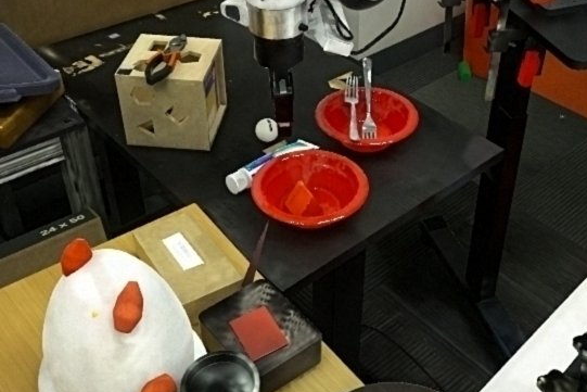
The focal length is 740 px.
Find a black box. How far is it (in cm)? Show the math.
Location: (257, 305)
Endpoints: (222, 299), (300, 374)
Size in the image = sqrt((300 - 222)^2 + (374 - 299)^2) = 108 px
True size: about 13.1 cm
Depth = focal length * true size / size in the image = 740 * 13.1 / 108 = 89.8 cm
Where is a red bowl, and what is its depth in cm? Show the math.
Location: (331, 189)
Endpoints: (250, 189), (368, 189)
Size in the image = 368 - 250 = 118 px
True size: about 17.6 cm
Depth = focal length * true size / size in the image = 740 * 17.6 / 118 = 110.4 cm
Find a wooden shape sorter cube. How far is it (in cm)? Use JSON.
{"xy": [205, 62], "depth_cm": 122.9}
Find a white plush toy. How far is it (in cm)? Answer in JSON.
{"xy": [110, 300], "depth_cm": 70.1}
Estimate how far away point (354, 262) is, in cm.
134.6
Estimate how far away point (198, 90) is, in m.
1.20
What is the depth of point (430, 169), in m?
1.24
